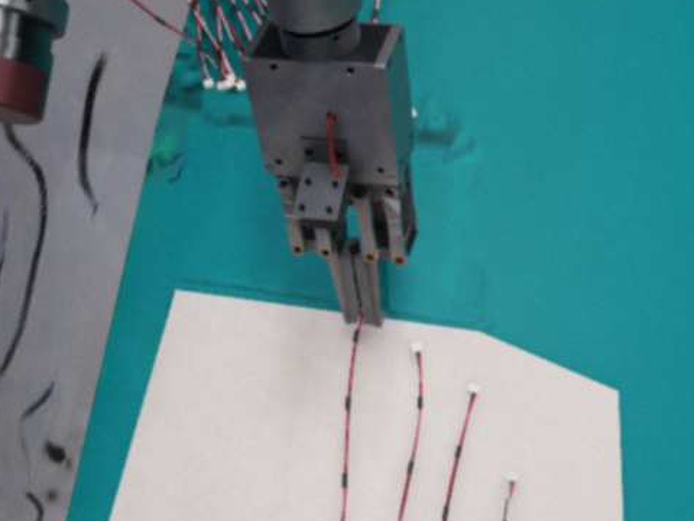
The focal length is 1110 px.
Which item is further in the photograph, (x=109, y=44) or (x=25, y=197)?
(x=109, y=44)

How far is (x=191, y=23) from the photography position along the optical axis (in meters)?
0.900

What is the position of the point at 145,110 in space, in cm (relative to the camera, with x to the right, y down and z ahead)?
(-32.9, -24.4, 181.0)

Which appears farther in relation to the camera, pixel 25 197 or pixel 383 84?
pixel 25 197

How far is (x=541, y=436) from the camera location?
0.727 meters

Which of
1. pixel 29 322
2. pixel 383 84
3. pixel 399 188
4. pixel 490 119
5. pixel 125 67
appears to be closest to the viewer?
pixel 383 84

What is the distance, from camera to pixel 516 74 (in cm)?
86.6

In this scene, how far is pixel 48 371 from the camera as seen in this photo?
5.252 feet

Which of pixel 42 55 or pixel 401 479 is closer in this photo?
pixel 42 55

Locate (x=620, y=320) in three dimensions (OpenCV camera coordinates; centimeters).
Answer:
(18.9, 4.1, 76.7)

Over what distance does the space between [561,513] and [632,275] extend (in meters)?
0.181

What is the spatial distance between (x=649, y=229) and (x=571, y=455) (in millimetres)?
182

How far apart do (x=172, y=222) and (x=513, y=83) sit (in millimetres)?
283

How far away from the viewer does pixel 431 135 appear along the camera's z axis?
84.2 cm

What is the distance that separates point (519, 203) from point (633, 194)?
83mm

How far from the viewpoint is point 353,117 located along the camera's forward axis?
60.3 cm

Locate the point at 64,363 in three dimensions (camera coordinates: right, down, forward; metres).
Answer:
(-0.412, 0.151, 1.606)

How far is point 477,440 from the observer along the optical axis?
0.727 metres

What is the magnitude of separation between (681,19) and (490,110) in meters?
0.176

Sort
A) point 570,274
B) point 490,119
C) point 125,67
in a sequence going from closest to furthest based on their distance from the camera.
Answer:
point 570,274 < point 490,119 < point 125,67

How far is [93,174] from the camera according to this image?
175.6 cm

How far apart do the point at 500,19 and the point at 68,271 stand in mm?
979

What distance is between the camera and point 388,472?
2.358 ft
